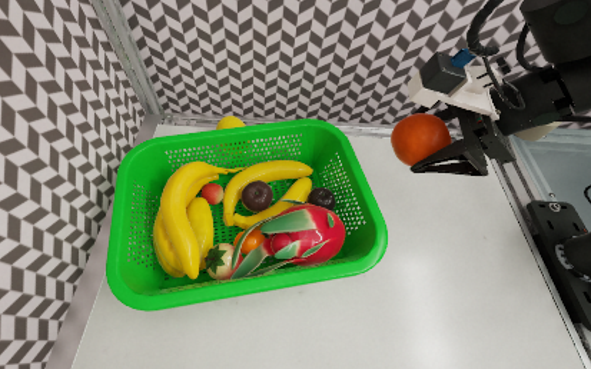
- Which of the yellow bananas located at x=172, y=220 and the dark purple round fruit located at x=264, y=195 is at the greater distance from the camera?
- the dark purple round fruit
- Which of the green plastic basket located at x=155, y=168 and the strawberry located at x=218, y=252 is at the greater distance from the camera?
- the green plastic basket
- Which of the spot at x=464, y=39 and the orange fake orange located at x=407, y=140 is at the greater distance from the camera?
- the spot at x=464, y=39
